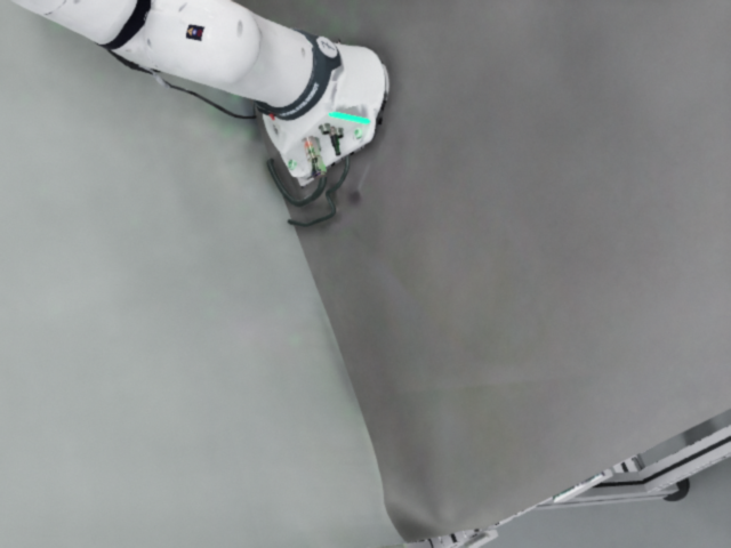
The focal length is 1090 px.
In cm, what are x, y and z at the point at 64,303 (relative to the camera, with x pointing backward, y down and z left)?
(-127.6, 3.4, 35.4)

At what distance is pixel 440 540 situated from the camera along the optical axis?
1473 millimetres

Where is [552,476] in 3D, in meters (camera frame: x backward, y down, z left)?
(-1.371, 0.256, -0.236)

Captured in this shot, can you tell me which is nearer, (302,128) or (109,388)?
(109,388)

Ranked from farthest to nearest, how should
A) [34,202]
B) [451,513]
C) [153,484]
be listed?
[451,513], [34,202], [153,484]

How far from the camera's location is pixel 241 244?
1593 mm

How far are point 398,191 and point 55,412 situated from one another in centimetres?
61.5

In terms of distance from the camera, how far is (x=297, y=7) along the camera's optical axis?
1758mm

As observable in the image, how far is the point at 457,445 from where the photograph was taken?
1.468 metres

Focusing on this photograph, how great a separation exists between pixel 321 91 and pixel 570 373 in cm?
52.1

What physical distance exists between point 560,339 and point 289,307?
1.370 ft

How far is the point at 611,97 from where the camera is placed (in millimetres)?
1376

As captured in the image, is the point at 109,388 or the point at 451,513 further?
the point at 451,513

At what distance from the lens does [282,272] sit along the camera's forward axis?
64.24 inches

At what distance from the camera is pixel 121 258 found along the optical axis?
4.558ft

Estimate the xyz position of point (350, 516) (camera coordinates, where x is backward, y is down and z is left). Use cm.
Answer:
(-146.4, 32.7, 2.1)

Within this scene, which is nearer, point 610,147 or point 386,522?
point 610,147

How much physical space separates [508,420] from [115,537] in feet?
1.737

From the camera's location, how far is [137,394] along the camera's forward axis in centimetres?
129.2

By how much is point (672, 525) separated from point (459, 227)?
865 millimetres

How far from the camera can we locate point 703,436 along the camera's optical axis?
2.006 metres

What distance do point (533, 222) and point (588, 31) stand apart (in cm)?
25.6

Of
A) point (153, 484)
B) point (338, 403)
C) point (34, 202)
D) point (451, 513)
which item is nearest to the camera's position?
point (153, 484)
